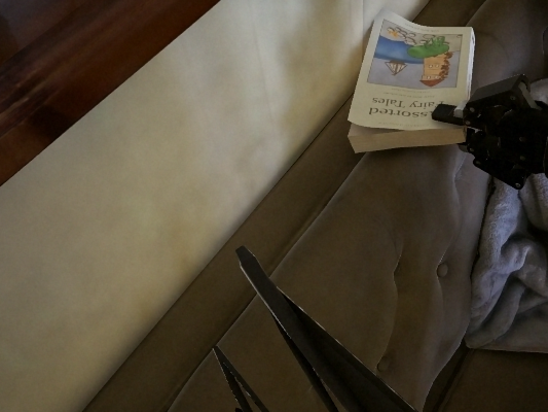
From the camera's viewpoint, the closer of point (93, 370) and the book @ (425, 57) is point (93, 370).
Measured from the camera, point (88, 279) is 0.475 m away.
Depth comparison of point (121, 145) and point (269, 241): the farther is point (269, 241).
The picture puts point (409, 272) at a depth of 0.685 m.
